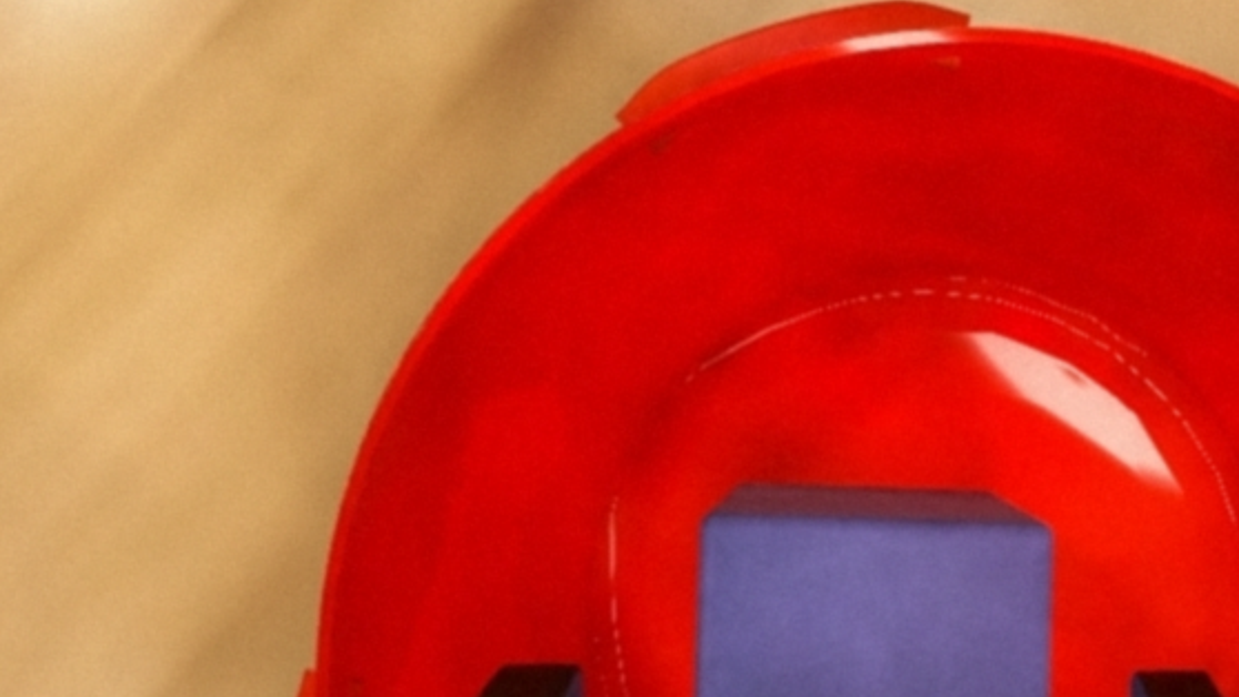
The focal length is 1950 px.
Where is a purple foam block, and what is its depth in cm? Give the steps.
Position in the image: (853, 609)
Endpoints: (695, 671), (1050, 682)
Span in the image = sqrt((1050 - 695)**2 + (682 - 671)**2) = 355 px
True span ~ 3.7 cm
Distance = focal length * true span / span in the image = 1950 * 3.7 / 355 = 20.3 cm
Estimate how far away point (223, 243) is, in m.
0.283
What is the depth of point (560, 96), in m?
0.285
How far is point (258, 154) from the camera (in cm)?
28.4
